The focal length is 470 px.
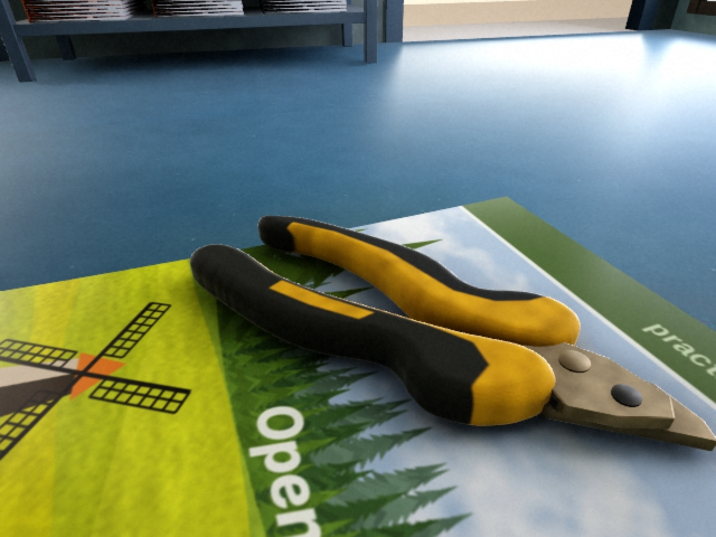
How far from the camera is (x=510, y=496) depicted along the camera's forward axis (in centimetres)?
11.0

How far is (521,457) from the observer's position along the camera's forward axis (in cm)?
11.9

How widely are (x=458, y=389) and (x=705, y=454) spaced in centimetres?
6.3

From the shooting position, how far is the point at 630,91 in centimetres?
91.7

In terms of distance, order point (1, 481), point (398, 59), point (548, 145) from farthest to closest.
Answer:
point (398, 59)
point (548, 145)
point (1, 481)

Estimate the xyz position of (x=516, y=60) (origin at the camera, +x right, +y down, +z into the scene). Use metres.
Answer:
(0.418, -0.548, 1.230)

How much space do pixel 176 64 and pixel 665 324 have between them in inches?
55.01

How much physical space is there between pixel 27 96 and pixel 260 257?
105.7 cm

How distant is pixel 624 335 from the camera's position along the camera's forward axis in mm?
155

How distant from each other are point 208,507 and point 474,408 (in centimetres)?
6.9

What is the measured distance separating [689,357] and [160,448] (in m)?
0.158

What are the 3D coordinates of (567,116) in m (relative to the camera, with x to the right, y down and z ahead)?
(0.347, -0.250, 0.770)

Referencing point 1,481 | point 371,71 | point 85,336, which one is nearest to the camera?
point 1,481

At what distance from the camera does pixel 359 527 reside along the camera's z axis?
0.105 m

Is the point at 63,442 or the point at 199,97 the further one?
the point at 199,97

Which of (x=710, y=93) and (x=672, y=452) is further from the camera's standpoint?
(x=710, y=93)

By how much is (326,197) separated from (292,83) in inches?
24.76

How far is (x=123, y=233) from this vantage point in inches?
17.79

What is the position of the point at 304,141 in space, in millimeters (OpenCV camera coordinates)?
(-78, -186, 684)

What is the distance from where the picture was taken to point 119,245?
1.416 ft

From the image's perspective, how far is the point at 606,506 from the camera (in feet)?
0.351

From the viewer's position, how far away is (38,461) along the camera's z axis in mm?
122
